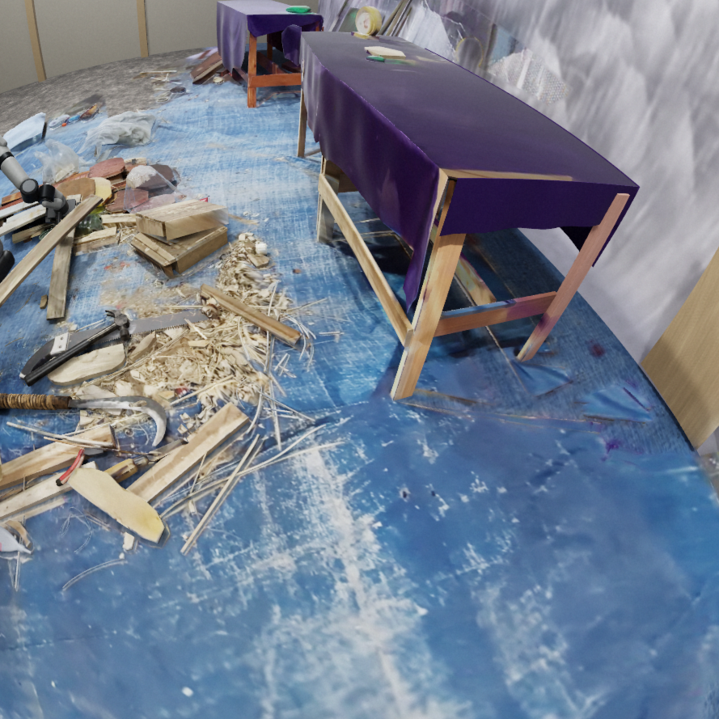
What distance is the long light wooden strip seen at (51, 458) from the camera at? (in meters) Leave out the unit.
0.745
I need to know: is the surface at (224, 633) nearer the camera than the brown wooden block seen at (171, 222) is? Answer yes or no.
yes
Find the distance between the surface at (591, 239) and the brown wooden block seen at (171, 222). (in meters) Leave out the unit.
1.160
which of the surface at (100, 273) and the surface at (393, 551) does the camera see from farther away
surface at (100, 273)
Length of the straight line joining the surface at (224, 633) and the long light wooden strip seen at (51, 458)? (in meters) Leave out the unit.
0.561
